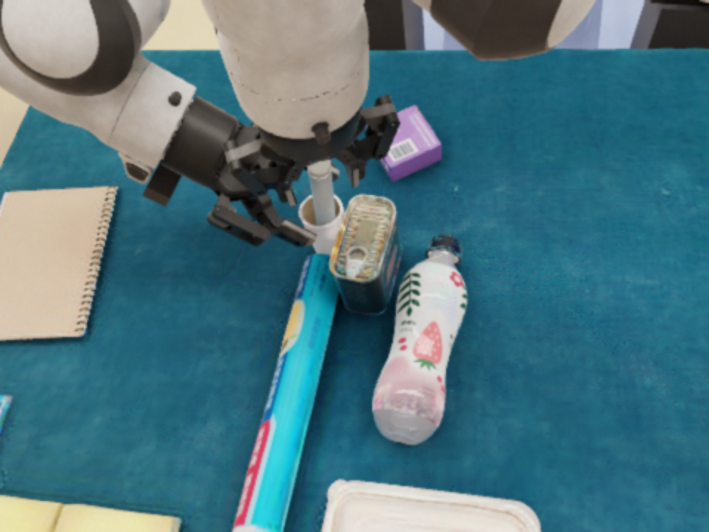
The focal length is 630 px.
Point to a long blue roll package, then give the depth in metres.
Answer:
(284, 426), 0.608 metres

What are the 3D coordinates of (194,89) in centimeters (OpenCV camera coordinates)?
(-14.9, -16.4, 59.4)

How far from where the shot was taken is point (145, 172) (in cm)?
63.6

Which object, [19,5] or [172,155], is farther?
[172,155]

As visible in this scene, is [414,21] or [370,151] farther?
[414,21]

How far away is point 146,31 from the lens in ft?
1.637

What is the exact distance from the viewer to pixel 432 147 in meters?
0.754

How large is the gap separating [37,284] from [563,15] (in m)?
0.682

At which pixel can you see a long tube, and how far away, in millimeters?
(324, 215), 631 millimeters

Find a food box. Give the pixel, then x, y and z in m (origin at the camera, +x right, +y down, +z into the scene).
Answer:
(532, 516), at (0.153, 0.215, 0.542)

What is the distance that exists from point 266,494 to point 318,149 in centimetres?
32.8

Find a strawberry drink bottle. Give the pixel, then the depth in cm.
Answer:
(440, 287), 62.4 cm

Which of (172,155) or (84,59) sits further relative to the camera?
(172,155)

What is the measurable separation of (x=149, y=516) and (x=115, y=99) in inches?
15.13

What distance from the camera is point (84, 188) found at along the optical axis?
0.825 metres

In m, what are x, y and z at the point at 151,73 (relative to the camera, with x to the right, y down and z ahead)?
(-0.182, -0.173, 0.573)

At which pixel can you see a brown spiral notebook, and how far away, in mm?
[33,282], 768 mm

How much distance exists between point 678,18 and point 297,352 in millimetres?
690

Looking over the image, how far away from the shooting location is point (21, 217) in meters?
0.817

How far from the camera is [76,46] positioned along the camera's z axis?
1.434ft

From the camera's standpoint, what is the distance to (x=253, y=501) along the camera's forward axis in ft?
1.901

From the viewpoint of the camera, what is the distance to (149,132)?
0.569 meters

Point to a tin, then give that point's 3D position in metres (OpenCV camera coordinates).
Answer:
(383, 281), at (0.030, 0.016, 0.652)
